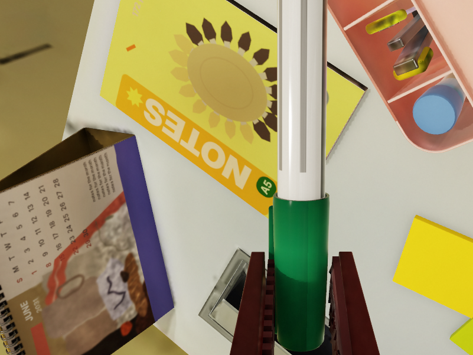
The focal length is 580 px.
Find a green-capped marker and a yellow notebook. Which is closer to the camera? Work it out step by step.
Green-capped marker: at (309, 101), depth ≈ 15.3 cm
Yellow notebook: at (203, 59), depth ≈ 51.8 cm
Comparison: 15.3 < 51.8
Closer: green-capped marker
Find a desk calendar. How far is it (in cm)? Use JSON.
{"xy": [104, 277], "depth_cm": 62.2}
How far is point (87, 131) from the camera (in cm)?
64.8
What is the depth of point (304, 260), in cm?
15.9
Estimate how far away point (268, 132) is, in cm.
51.9
